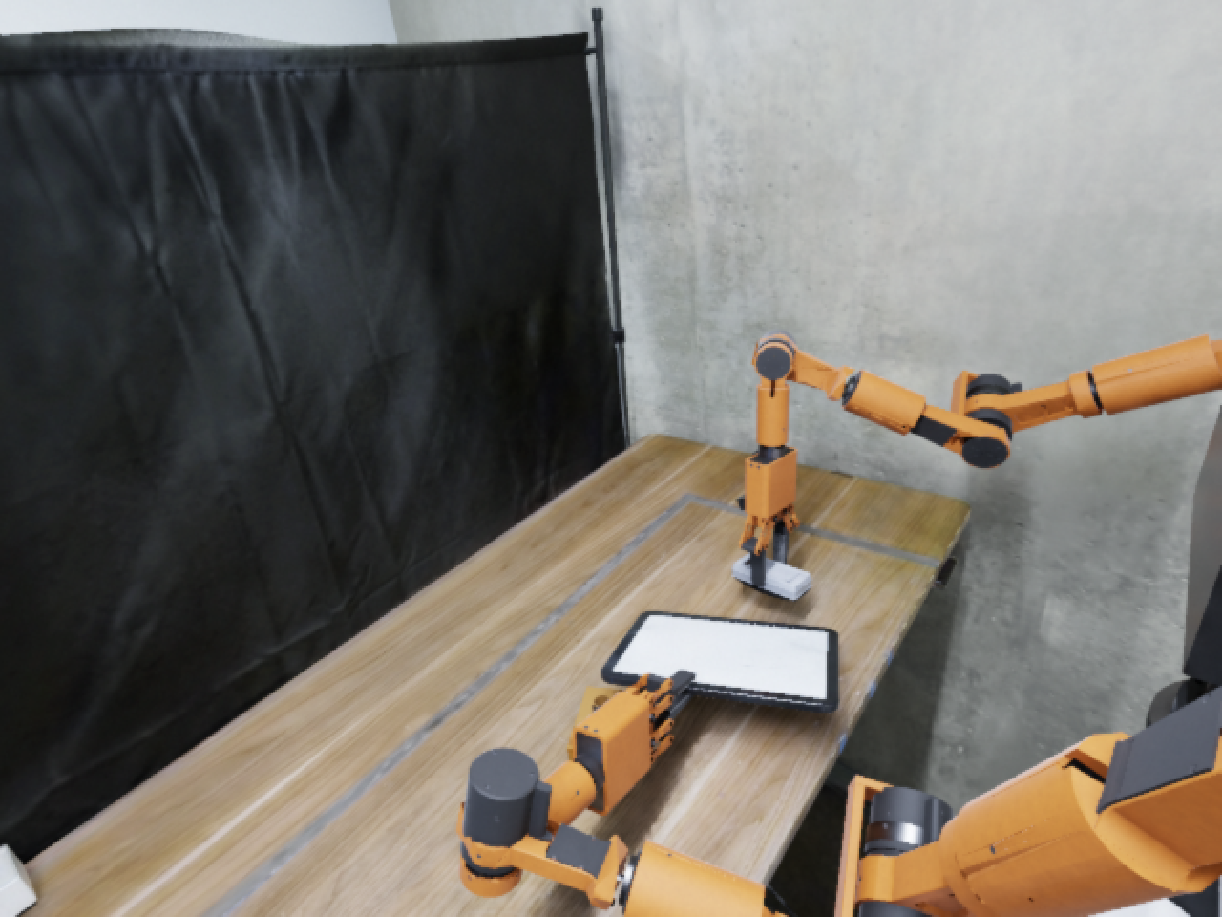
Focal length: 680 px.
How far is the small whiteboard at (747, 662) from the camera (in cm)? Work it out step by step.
Physical span ≈ 27.8 cm
Edges: (615, 649), (838, 671)
Span in the image = √((838 - 615)² + (671 - 649)²) = 224 px
Distance from the camera = focal length × physical span / span in the image = 680 × 27.8 / 224 = 84.4 cm
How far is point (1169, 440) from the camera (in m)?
1.04
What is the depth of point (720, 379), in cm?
150.8
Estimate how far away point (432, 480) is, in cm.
120.8
